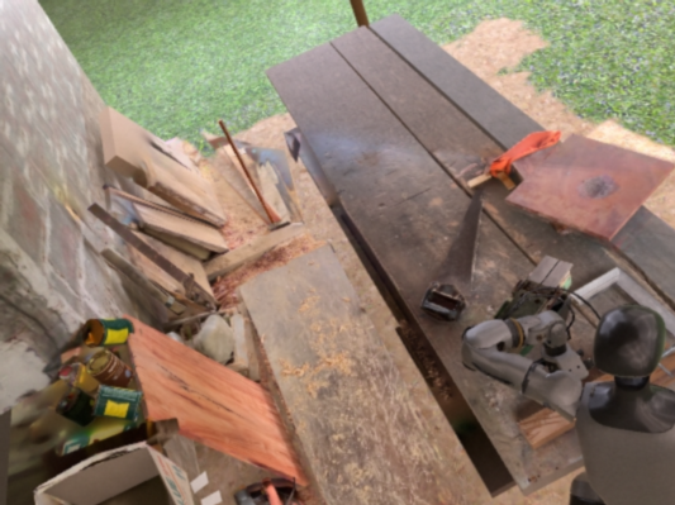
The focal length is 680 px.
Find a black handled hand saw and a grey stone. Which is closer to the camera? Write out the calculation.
Black handled hand saw: at (457, 276), depth ≈ 195.1 cm
Grey stone: at (215, 346), depth ≈ 282.7 cm
Depths: 195.1 < 282.7
Closer to the camera: black handled hand saw
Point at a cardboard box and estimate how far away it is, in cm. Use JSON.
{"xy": [99, 485], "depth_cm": 183.9}
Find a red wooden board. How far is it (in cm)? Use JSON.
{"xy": [559, 171], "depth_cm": 208.0}
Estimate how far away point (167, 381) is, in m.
2.250
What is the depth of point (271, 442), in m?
2.536
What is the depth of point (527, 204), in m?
2.012
